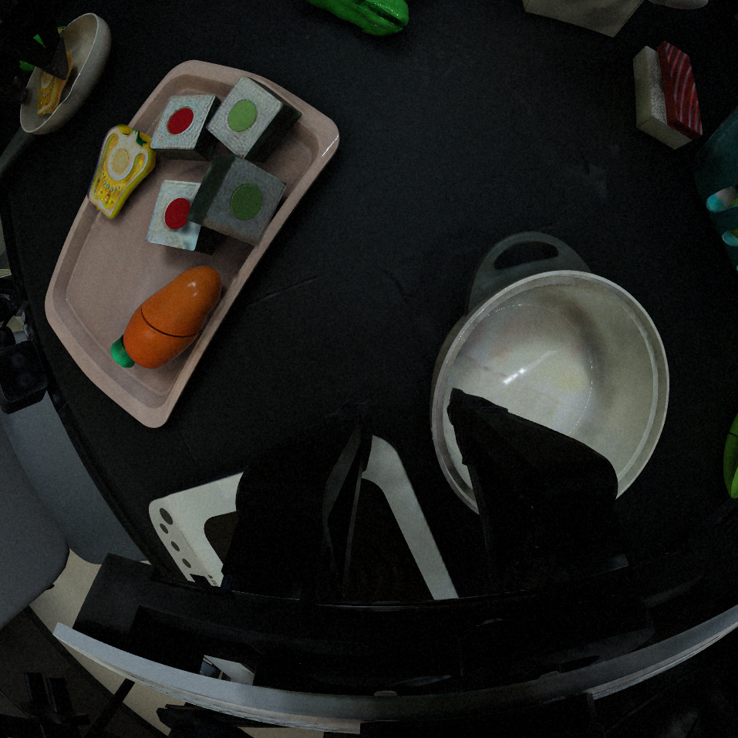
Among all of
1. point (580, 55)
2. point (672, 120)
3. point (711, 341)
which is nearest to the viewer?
point (672, 120)

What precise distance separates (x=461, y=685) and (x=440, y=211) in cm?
36.8

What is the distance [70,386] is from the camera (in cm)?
21.9

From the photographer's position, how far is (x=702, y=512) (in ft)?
0.645

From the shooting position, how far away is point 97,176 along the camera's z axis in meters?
0.172

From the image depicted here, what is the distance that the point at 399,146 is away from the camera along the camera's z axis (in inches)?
6.93

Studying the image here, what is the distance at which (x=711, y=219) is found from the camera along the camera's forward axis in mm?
156

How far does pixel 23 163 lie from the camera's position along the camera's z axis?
0.630 feet

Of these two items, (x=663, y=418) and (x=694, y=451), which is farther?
(x=694, y=451)

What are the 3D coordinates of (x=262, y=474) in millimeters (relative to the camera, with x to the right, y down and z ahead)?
(-23, 23, 74)

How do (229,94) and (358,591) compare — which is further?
(358,591)

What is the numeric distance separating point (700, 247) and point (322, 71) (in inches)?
10.92

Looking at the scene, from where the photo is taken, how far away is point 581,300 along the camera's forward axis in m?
0.160

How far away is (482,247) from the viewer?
0.182m

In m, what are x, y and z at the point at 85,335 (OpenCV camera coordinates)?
(-0.204, -0.023, 0.205)

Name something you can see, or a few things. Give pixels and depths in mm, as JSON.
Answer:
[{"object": "orange toy", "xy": [182, 296], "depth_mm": 163}, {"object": "toy food cube", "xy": [252, 106], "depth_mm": 147}, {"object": "yellow toy", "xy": [119, 172], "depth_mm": 169}]

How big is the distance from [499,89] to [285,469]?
9.08 inches

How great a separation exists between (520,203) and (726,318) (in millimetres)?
186
